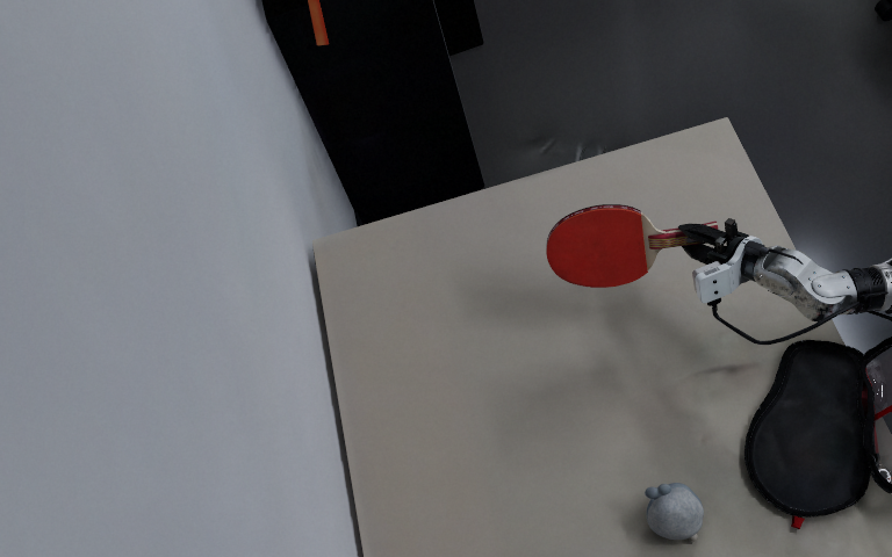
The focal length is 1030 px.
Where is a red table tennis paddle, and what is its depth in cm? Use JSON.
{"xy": [603, 252], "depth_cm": 156.2}
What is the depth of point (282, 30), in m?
2.304
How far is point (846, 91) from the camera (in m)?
2.834
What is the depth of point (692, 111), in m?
2.904
